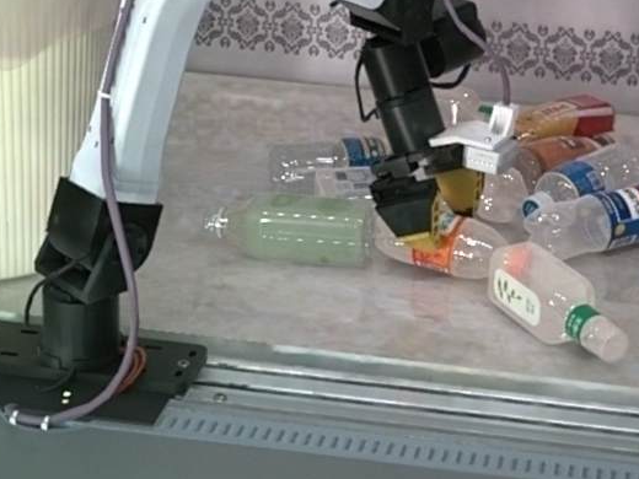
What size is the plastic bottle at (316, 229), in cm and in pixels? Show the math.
Real size ≈ 15.4 cm
Endpoints: (216, 222), (373, 233)
Apparent size = √((373 - 216)² + (233 - 222)²) = 157 px
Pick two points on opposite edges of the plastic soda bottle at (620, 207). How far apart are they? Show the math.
Real size ≈ 5.9 cm
Endpoints: (616, 187), (628, 244)
Apparent size = √((628 - 616)² + (244 - 187)²) = 58 px
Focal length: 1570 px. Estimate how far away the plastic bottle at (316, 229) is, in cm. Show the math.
Distance = focal length · real size / apparent size = 1570 · 15.4 / 157 = 154.0 cm
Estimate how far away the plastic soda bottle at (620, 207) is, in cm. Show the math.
Distance = focal length · real size / apparent size = 1570 · 5.9 / 58 = 159.7 cm
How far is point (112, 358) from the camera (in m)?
1.305
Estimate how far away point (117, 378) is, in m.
1.229
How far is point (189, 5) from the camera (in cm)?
127.6
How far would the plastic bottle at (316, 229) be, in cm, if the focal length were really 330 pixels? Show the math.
Distance = focal length · real size / apparent size = 330 · 15.4 / 157 = 32.4 cm
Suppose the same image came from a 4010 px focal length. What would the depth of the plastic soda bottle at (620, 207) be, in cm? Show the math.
Distance = focal length · real size / apparent size = 4010 · 5.9 / 58 = 407.9 cm
